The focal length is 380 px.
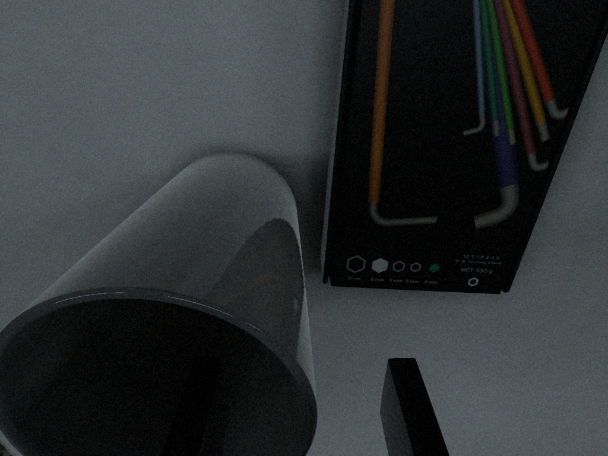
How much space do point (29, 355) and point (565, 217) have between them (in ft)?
0.819

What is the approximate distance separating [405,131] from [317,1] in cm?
6.9

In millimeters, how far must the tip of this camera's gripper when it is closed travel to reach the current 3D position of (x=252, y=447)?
43

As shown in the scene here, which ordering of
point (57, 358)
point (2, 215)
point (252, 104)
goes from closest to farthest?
1. point (57, 358)
2. point (252, 104)
3. point (2, 215)

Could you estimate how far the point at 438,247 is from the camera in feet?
0.609

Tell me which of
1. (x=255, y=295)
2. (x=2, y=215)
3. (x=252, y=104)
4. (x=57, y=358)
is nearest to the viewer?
(x=255, y=295)

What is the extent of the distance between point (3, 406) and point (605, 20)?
0.749 ft

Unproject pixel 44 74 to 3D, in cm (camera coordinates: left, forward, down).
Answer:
(12.1, 17.9, -7.2)

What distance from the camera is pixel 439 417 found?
29.1cm

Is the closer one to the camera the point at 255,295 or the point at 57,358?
the point at 255,295

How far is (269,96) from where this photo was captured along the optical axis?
184 millimetres

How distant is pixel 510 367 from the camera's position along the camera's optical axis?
0.267m

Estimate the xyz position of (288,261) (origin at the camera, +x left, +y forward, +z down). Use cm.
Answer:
(0.5, 12.7, 1.1)

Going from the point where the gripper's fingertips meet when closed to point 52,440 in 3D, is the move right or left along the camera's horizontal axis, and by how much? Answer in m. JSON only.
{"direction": "left", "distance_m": 0.074}

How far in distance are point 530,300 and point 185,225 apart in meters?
0.223

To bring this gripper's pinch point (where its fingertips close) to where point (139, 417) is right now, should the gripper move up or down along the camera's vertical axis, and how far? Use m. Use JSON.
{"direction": "down", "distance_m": 0.027}

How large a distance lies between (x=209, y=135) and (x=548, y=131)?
153 mm

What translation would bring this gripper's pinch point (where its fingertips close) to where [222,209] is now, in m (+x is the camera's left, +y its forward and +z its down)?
(0.027, 0.023, -0.046)

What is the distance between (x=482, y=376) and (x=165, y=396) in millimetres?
222

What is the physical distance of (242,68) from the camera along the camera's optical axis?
17.8cm

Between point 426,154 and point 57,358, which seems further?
point 426,154

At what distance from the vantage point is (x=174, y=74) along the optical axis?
0.588 ft

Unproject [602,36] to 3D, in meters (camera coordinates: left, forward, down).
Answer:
(-0.111, 0.143, -0.071)

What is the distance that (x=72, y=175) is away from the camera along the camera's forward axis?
0.202 meters

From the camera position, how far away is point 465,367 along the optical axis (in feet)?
0.876

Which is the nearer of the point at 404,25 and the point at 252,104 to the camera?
the point at 404,25

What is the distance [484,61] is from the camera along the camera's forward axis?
5.78 inches
